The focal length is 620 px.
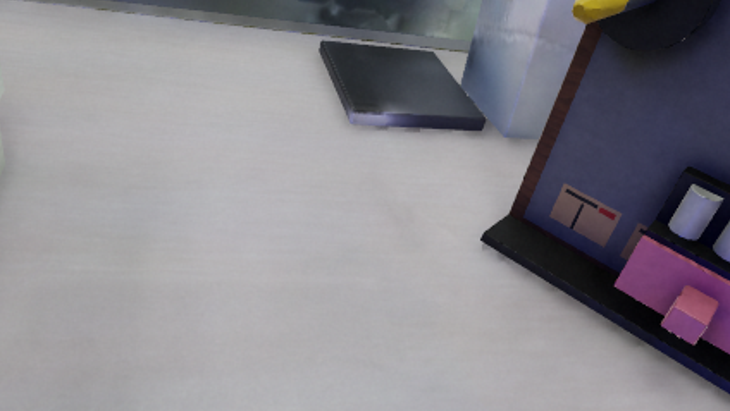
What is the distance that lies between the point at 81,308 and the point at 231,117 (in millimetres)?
165

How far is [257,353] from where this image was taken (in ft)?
0.733

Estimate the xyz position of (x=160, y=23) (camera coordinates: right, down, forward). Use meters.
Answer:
(-0.148, -0.133, 0.456)

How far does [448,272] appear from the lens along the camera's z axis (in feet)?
0.930

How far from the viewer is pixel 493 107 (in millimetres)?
425

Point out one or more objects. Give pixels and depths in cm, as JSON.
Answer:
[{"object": "black notebook", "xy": [403, 95], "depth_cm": 41.0}]

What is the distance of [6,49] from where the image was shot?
1.233ft

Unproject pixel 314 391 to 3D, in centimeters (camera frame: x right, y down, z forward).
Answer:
(-1.8, 6.5, 21.5)

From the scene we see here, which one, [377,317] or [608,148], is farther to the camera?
[608,148]

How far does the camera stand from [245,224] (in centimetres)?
28.3

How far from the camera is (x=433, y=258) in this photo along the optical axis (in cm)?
29.0

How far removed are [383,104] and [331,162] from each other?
0.071 metres

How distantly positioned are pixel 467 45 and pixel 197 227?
361 millimetres

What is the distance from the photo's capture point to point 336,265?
27.2 centimetres

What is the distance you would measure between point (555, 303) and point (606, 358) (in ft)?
0.111

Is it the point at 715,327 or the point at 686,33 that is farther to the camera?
the point at 715,327

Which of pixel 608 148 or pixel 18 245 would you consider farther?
pixel 608 148

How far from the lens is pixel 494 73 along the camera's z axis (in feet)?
1.381
